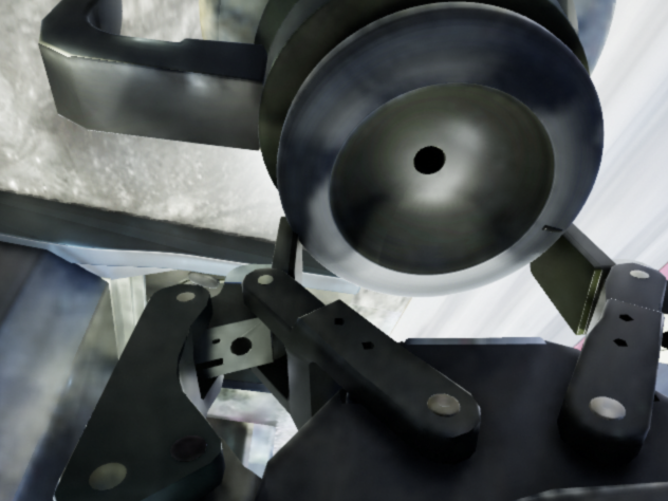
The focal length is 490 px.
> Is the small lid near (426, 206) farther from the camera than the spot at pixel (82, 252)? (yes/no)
No.
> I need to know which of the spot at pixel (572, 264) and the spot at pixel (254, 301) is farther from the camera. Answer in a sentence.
Seen from the camera, of the spot at pixel (572, 264) and the spot at pixel (254, 301) the further one is the spot at pixel (572, 264).
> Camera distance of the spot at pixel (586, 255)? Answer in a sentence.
The distance between the lens and the spot at pixel (586, 255) is 13.5cm.
